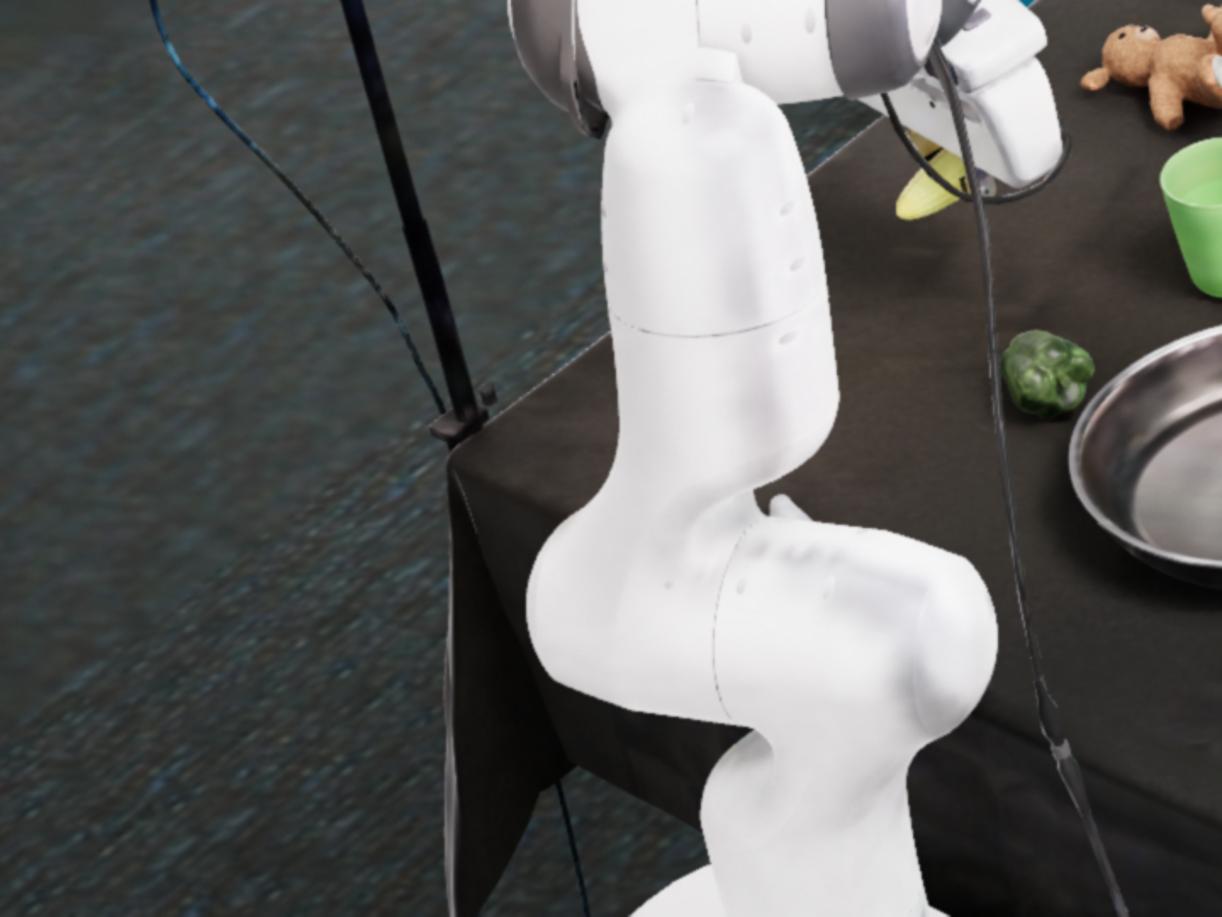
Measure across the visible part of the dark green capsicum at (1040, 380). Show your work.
Real size ~ 5.0 cm
Edge pixels: (1027, 412), (1059, 337)
Size in pixels = sqrt((1059 - 1027)**2 + (412 - 337)**2) = 82 px
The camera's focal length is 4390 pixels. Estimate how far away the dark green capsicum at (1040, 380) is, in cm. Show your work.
Distance from the camera = focal length * real size / size in pixels = 4390 * 5.0 / 82 = 267.7 cm
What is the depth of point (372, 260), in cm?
400.7
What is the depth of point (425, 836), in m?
3.368
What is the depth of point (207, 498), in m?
3.767
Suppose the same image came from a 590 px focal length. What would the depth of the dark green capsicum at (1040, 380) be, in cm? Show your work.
Distance from the camera = focal length * real size / size in pixels = 590 * 5.0 / 82 = 36.0 cm
